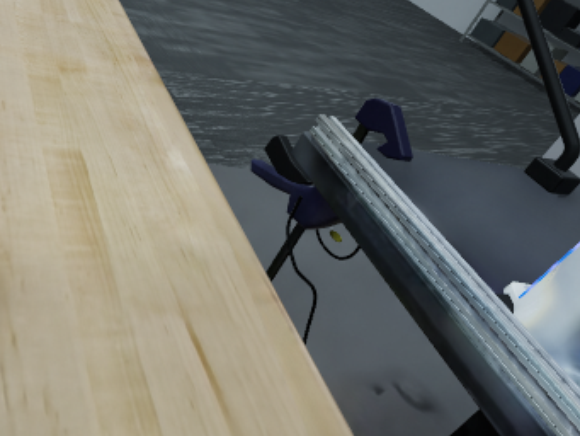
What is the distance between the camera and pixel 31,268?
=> It's roughly 0.259 m from the lens.
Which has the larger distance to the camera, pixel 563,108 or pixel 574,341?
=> I'd go with pixel 563,108.
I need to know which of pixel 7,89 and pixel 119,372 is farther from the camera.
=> It would be pixel 7,89.
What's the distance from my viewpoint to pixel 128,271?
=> It's roughly 0.291 m from the lens.
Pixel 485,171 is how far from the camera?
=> It's about 0.826 m away.
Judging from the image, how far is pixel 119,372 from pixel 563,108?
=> Close to 0.792 m.
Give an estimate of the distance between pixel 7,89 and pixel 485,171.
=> approx 0.648 m
